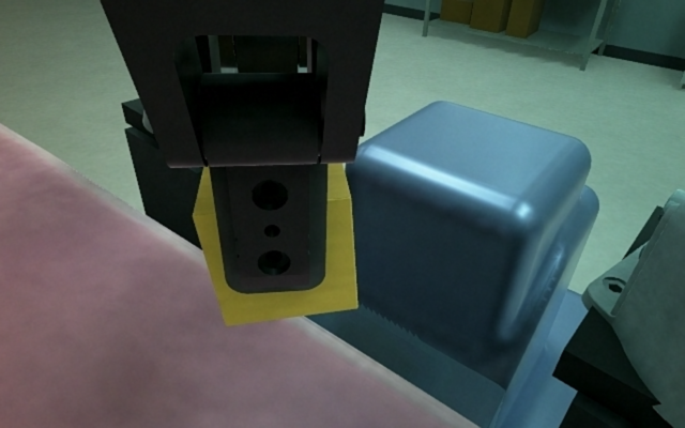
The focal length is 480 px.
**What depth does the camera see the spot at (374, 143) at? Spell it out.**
Four hundred eighty-seven millimetres

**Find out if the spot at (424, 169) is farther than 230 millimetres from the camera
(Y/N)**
Y

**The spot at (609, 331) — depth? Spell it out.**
Two hundred seventy-nine millimetres

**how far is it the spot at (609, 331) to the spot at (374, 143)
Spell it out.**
Two hundred eighty millimetres

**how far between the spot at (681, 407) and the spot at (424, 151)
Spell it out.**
Three hundred two millimetres

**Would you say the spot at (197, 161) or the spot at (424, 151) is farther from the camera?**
The spot at (424, 151)

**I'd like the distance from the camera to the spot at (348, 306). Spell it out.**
One hundred sixteen millimetres

